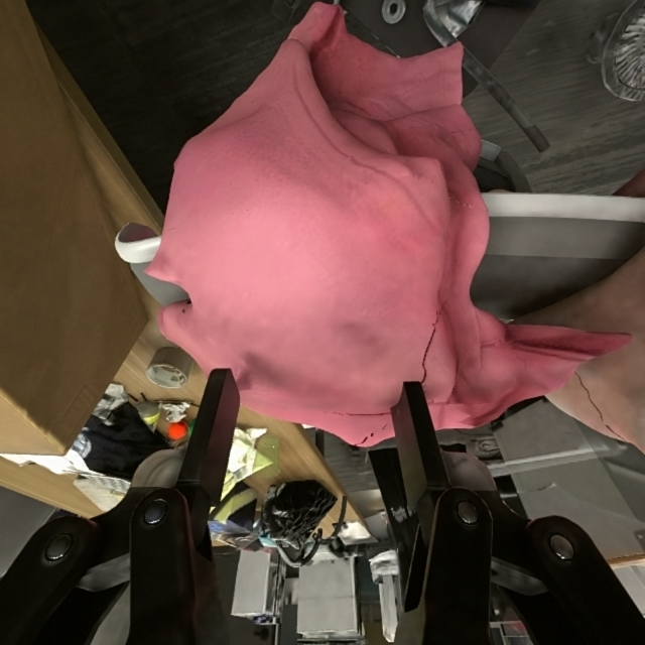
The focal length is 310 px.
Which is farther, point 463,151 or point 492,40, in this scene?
point 492,40

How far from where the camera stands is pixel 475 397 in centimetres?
12.5

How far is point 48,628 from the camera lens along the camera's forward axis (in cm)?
7.1

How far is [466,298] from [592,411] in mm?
93

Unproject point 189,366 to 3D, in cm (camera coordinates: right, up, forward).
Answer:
(-28.0, -9.3, 66.0)

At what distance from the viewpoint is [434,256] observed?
102 mm

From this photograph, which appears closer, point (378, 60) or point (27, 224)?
point (378, 60)

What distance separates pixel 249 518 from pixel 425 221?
4.298ft

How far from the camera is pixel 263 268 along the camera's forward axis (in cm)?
10.4

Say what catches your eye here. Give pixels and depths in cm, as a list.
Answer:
- black bag (296,515): 103.2 cm
- pink shirt (365,302): 9.8 cm

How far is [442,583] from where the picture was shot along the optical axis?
62 mm

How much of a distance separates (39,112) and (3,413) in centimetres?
33.1

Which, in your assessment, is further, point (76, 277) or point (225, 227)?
point (76, 277)

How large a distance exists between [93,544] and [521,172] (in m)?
0.690

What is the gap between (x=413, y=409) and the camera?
9.3 centimetres

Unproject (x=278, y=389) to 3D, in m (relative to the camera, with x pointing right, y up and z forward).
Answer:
(-0.018, -0.027, 0.127)

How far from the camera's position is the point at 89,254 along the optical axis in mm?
427

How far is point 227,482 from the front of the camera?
947 millimetres
